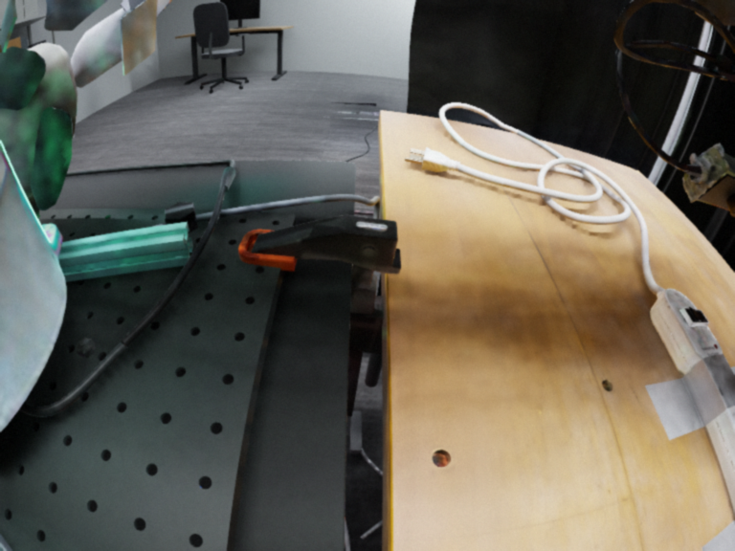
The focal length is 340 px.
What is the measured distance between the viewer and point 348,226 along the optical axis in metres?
0.197

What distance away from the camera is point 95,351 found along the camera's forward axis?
0.143 meters

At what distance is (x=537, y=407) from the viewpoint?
17.4 centimetres

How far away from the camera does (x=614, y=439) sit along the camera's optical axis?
0.156m

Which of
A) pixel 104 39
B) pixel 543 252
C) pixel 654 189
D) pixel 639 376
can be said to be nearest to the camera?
pixel 104 39

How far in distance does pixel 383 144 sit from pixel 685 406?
0.436 meters

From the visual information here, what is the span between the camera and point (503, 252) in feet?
0.923

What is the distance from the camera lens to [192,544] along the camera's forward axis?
92 mm

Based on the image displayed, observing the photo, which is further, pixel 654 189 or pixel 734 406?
pixel 654 189

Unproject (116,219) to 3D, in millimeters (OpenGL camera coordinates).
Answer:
(-205, 46, -228)

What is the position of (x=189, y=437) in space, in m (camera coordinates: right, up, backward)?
(-0.077, -0.070, -0.123)

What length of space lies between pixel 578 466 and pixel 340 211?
9.86 inches

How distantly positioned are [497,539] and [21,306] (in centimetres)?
23.3

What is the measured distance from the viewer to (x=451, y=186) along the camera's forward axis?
0.361 metres

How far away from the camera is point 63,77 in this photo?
0.129 m

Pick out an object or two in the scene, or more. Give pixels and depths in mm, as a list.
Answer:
- white power cord (432, 160): 361 mm
- duct tape (684, 398): 175 mm
- white power strip (692, 343): 183 mm

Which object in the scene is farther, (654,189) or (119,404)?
(654,189)

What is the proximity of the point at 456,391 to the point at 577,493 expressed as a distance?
0.305ft
